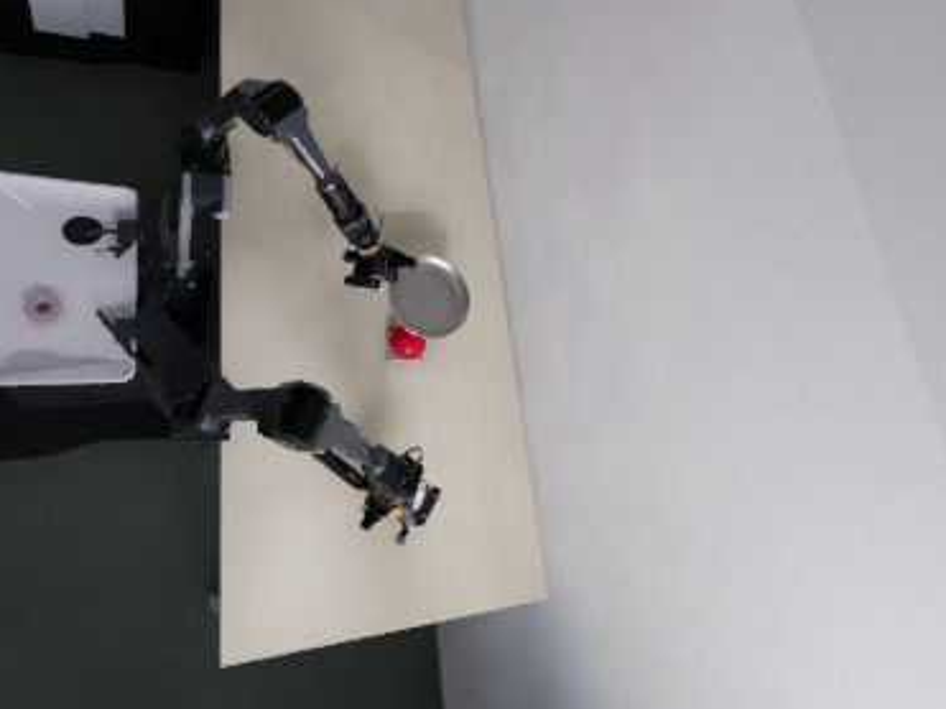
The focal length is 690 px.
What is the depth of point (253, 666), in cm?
192.1
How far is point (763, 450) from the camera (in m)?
1.034
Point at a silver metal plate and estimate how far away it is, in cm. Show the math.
Pixel: (424, 302)
Edge pixels: (428, 255), (428, 339)
Size in the image = 339 − 255 = 84 px
Actual size ≈ 20.0 cm
Distance = focal length × actual size / size in the image = 690 × 20.0 / 84 = 164.3 cm
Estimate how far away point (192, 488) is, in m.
2.012
